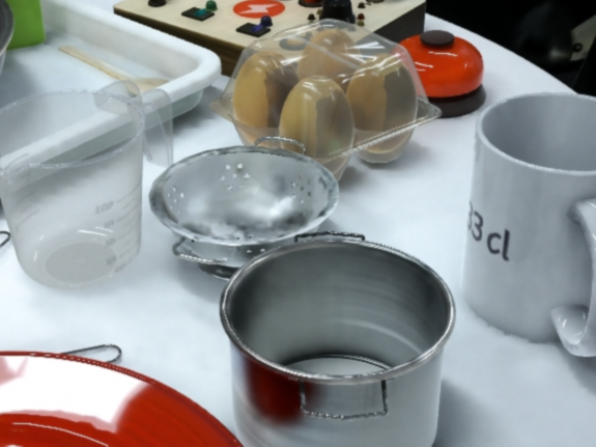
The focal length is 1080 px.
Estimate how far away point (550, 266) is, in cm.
49.5
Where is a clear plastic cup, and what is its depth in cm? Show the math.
Location: (75, 233)
Endpoints: (70, 89), (102, 285)
Span in the image = √((102 - 70)² + (285 - 89)²) = 199 px
Physical span ≈ 10.8 cm
Depth = focal length · physical span / span in the image = 1080 · 10.8 / 199 = 58.6 cm
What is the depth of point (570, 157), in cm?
54.7
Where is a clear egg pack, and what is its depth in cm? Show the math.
Location: (355, 89)
Endpoints: (239, 57), (411, 136)
Span in the image = √((411 - 239)² + (136 - 57)²) = 189 px
Physical span ≈ 11.5 cm
Depth = focal length · physical span / span in the image = 1080 · 11.5 / 189 = 65.7 cm
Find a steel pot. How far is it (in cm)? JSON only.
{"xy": [321, 360], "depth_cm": 51.3}
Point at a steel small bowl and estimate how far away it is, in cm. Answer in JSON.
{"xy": [267, 171], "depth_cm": 61.2}
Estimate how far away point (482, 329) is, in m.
0.530
